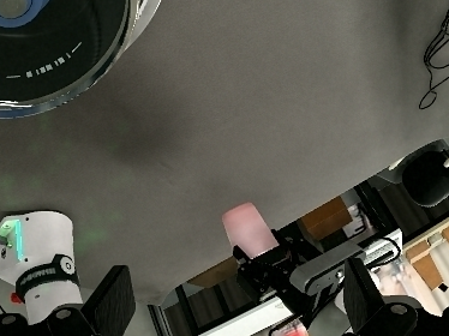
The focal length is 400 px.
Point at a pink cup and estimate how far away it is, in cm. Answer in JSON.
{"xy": [240, 220], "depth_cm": 63.6}
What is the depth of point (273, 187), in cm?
102.4
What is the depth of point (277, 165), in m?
0.938
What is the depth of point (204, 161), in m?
0.796
